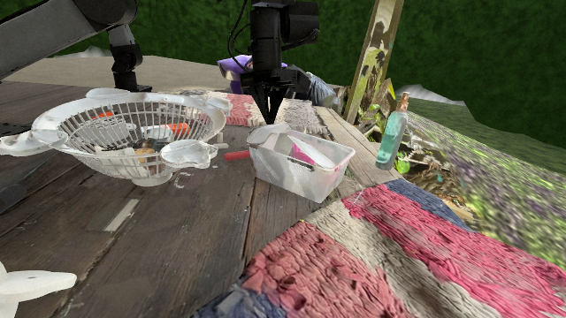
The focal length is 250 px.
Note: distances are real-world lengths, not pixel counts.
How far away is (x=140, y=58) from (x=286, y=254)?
81.2 centimetres

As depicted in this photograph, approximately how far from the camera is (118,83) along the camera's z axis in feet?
2.568

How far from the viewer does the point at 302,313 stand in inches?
8.49

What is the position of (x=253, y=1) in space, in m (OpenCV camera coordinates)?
(-0.055, -0.291, 0.459)

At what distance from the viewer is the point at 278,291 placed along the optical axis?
9.19 inches

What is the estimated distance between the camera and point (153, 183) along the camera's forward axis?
0.382m

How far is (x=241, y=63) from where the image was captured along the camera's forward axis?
1.131 meters

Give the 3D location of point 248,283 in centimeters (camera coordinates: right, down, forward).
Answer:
(-3.3, 12.0, 24.0)

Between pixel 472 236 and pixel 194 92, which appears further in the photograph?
pixel 194 92

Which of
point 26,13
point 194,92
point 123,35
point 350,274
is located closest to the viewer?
point 350,274

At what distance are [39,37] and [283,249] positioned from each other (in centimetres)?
46.1

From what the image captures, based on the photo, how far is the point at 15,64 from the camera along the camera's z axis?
37.0 cm

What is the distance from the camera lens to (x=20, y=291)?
17.6 centimetres

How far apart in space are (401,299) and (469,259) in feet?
0.407

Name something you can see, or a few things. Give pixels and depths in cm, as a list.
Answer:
- red handled screwdriver (232, 157): 48.3 cm
- clear bottle (397, 124): 47.1 cm
- white fan grille (154, 169): 35.3 cm
- white fan blade (281, 143): 40.8 cm

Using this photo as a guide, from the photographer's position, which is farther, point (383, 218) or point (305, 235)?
point (383, 218)

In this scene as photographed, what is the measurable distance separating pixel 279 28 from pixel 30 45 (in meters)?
0.382

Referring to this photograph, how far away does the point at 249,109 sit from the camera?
29.92 inches
